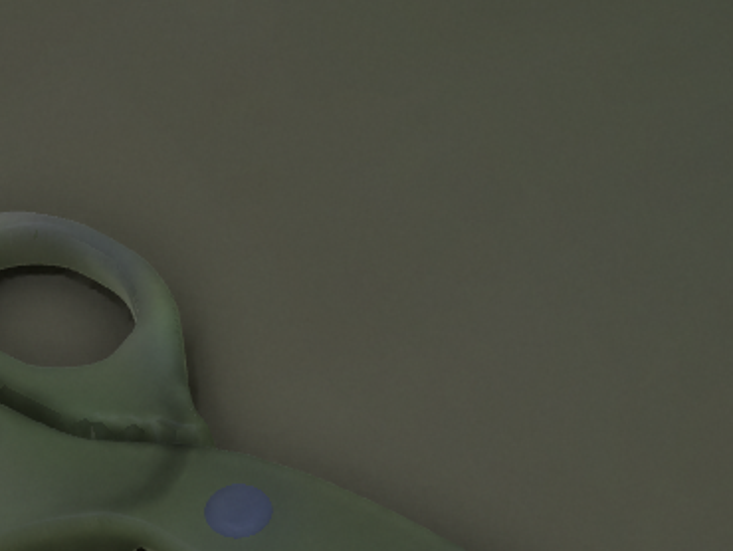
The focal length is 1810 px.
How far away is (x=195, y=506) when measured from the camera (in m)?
0.212

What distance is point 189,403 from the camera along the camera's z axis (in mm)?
224

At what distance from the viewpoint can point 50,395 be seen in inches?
8.85

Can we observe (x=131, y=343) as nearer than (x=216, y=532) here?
No

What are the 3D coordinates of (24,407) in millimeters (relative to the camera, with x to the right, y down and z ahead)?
(-43, 17, 226)

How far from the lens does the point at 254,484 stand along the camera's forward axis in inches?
8.45

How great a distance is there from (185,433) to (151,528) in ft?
0.049

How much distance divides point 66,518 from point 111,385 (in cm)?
2.1

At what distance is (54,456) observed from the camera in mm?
217

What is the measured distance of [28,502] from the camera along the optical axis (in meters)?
0.212

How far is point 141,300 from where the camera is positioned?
23.8cm

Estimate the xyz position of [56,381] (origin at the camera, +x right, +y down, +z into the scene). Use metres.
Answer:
(-0.039, 0.013, 0.226)

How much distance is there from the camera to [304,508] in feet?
0.696

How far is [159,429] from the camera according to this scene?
221mm

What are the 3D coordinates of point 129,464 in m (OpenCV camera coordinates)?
(-0.029, 0.023, 0.217)

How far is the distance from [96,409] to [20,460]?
1.2cm
